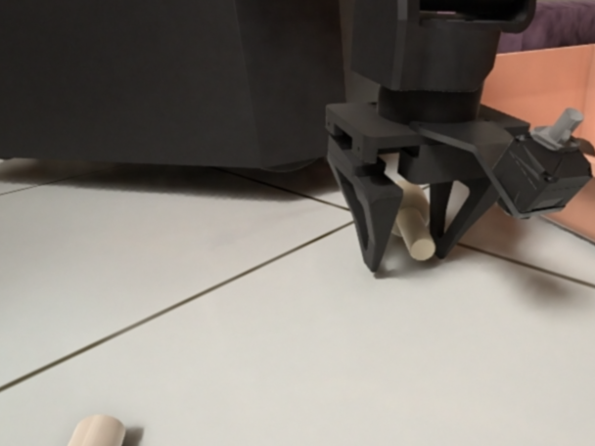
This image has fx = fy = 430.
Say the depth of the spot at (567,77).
The spot at (567,77) sits about 0.436 meters away.
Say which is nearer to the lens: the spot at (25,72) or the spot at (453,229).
The spot at (453,229) is in front.
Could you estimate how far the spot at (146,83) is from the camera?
I'd estimate 0.413 meters.
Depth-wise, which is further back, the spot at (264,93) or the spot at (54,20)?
The spot at (54,20) lies farther out.
